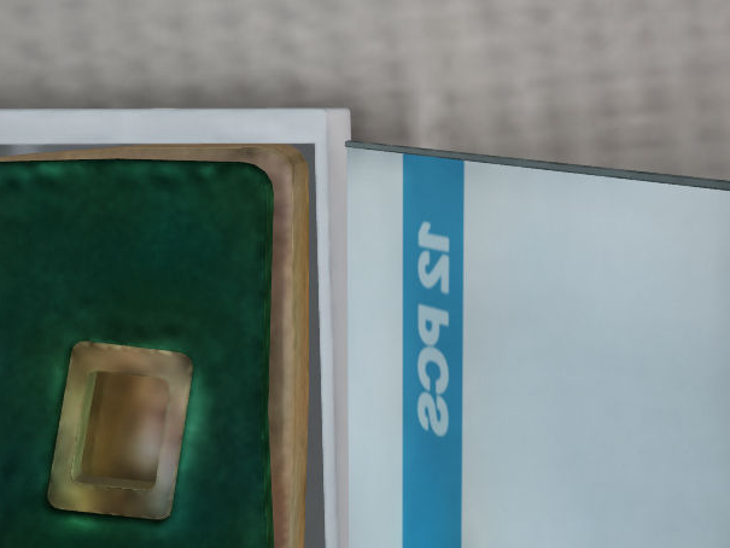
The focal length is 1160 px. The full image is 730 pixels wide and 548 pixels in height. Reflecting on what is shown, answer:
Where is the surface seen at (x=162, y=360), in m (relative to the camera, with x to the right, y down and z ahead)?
(-0.041, 0.018, 0.244)

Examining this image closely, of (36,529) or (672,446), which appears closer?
(672,446)

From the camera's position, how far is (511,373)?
193 millimetres

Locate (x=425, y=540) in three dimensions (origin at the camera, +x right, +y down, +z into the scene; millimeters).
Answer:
(11, 50, 217)

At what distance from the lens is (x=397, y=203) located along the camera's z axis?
21.5 centimetres

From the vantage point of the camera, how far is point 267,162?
0.794ft

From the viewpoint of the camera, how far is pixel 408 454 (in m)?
0.22

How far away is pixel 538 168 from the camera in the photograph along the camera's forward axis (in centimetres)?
18.3

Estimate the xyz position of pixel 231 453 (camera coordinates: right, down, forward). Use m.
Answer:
(-0.027, 0.037, 0.244)

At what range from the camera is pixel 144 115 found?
0.23 meters

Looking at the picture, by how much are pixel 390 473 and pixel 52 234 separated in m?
0.08

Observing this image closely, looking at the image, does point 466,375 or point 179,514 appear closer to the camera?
point 466,375

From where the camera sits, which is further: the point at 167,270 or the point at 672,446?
the point at 167,270

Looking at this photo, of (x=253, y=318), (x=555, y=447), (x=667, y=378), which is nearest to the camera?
(x=667, y=378)

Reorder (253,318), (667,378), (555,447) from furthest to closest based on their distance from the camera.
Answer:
(253,318) > (555,447) > (667,378)

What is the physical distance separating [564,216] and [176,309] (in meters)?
0.09

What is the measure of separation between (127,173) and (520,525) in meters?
0.10

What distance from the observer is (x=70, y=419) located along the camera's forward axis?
24.8 centimetres

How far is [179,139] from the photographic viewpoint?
9.14 inches

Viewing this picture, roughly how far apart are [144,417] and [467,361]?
8.3 cm

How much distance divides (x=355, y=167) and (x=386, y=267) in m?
0.02

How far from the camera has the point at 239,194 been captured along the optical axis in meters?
0.24

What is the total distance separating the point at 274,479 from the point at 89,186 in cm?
7.2
